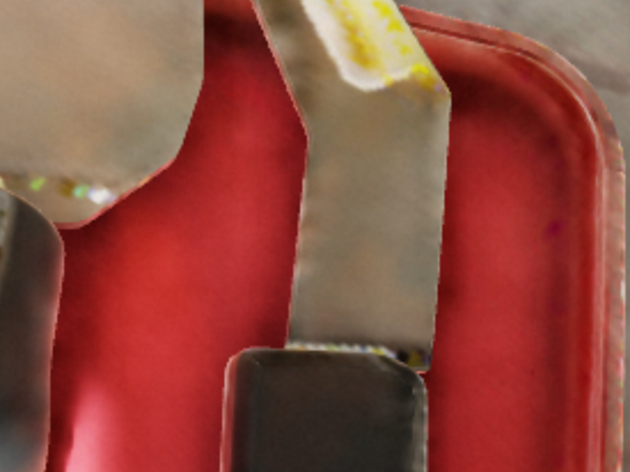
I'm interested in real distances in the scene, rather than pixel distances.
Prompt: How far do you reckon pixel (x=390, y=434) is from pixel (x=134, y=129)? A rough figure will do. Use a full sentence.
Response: The actual distance between pixel (x=390, y=434) and pixel (x=134, y=129) is close to 3 cm.

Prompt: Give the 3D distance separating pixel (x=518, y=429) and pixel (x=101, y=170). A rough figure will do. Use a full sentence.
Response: The real-world distance between pixel (x=518, y=429) and pixel (x=101, y=170) is approximately 4 cm.

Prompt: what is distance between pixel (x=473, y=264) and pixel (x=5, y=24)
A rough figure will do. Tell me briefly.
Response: Pixel (x=473, y=264) and pixel (x=5, y=24) are 4 cm apart.

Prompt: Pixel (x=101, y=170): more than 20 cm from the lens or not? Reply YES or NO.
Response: NO

